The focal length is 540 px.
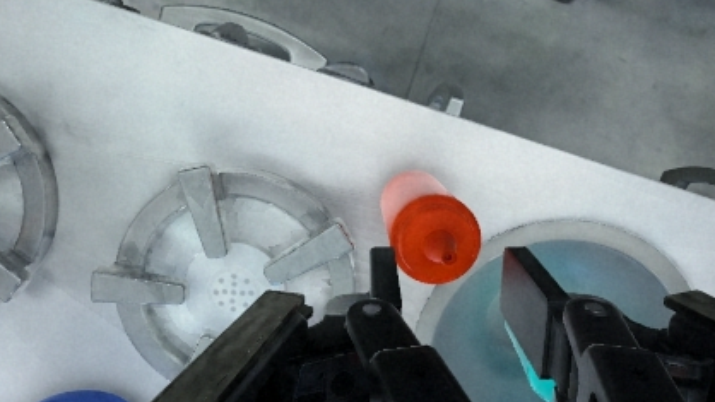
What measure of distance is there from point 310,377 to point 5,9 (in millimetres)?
271

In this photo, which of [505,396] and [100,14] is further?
[505,396]

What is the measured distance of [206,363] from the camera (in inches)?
3.74

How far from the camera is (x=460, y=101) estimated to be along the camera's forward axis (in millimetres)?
405

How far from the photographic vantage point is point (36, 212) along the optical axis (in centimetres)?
28.3

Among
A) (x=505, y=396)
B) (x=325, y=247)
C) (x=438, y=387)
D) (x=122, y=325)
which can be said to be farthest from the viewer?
(x=505, y=396)

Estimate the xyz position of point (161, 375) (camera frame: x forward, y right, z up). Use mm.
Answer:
(314, -114, -101)

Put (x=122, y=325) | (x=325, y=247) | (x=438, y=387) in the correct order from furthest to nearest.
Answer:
(x=122, y=325)
(x=325, y=247)
(x=438, y=387)

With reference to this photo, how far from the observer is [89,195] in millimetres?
293

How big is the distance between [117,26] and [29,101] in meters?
0.063

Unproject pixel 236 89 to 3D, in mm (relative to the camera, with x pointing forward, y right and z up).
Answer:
(283, -64, 59)

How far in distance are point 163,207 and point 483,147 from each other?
0.563ft

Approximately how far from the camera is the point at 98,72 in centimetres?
28.1

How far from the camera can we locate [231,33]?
31.5 centimetres

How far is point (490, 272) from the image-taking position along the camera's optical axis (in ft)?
1.167

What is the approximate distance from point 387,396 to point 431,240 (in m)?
0.108

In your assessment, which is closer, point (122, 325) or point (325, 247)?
point (325, 247)

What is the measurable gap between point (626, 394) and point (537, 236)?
21.4 cm

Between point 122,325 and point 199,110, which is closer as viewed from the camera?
point 199,110

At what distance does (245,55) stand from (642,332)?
22.4 cm

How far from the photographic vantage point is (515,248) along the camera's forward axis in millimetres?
162

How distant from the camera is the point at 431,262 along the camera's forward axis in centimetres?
20.3

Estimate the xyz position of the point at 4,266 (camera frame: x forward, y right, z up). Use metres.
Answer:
(0.275, -0.181, -0.033)
